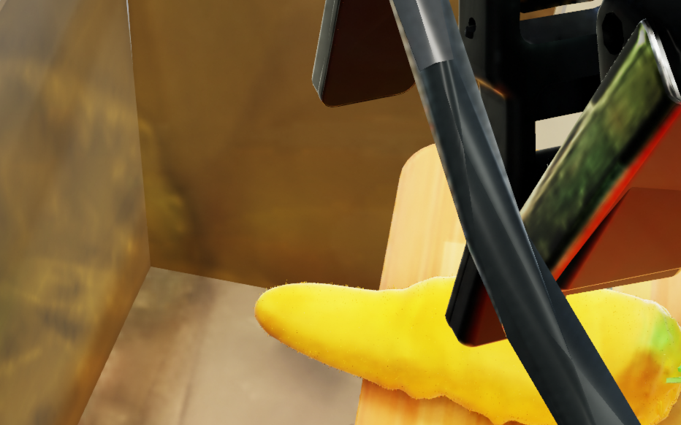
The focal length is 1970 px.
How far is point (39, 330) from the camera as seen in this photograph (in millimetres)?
1110

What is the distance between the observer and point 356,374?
53.7cm

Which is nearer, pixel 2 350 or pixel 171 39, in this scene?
pixel 2 350

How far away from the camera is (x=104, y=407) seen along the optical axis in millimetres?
1227

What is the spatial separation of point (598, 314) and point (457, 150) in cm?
34.7

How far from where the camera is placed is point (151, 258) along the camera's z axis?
51.07 inches

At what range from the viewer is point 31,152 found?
1031 mm

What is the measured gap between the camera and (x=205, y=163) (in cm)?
121.4

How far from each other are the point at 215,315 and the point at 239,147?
0.135 meters

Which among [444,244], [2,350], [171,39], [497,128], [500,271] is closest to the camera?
[500,271]

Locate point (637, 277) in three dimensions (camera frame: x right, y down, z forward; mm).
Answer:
(49, 11, 323)

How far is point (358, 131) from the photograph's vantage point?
1.159 m

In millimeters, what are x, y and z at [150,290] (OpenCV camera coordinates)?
(-124, 51, 1290)

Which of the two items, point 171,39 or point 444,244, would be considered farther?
point 171,39

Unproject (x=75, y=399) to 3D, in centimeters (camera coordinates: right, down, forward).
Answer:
(-16.3, 11.5, 120.6)

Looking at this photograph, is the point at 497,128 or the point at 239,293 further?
the point at 239,293

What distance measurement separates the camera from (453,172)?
17.4cm

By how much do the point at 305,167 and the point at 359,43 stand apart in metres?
0.801

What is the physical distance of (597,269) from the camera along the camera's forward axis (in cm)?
31.2

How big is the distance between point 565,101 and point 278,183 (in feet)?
2.882

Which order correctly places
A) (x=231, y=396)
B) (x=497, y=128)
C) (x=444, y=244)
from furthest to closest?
1. (x=231, y=396)
2. (x=444, y=244)
3. (x=497, y=128)

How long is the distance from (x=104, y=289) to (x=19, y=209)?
0.188 meters
